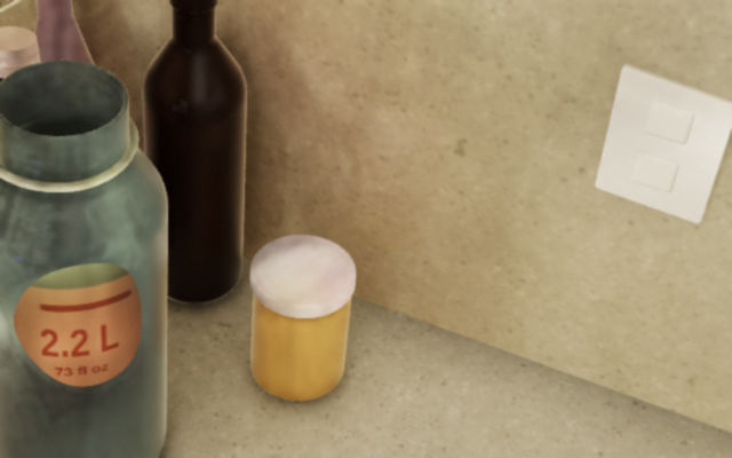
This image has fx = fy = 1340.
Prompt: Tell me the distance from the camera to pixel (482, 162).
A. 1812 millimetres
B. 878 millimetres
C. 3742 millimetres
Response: B

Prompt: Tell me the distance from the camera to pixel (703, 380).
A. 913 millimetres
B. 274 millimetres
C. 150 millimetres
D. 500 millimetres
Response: A

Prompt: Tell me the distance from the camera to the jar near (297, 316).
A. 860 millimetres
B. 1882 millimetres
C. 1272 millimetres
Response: A

